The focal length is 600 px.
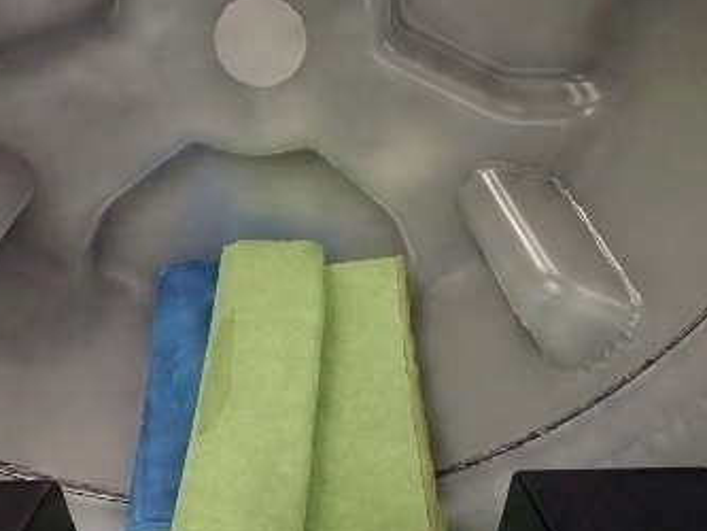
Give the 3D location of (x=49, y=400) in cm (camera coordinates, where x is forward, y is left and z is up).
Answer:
(17.8, 9.3, -4.1)

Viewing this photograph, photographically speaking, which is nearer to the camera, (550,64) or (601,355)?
(601,355)

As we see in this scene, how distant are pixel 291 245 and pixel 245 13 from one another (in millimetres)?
76

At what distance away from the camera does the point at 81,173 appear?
0.607 feet

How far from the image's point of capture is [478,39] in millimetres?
190

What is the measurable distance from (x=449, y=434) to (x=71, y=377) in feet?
0.40

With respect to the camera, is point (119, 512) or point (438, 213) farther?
point (438, 213)

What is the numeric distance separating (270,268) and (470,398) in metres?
0.07

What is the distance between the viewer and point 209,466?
0.496 ft

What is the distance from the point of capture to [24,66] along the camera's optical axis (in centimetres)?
16.5

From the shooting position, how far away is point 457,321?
213 mm

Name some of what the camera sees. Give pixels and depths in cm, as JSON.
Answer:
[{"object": "green cloth", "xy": [285, 455], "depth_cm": 15.5}]

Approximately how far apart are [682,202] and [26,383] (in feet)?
0.63

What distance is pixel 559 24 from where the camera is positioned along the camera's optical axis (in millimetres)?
190

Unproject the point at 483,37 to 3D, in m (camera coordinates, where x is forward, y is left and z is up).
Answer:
(0.190, -0.040, 0.071)

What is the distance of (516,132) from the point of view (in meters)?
0.19

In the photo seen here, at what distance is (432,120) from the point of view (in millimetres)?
188

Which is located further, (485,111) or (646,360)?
(485,111)
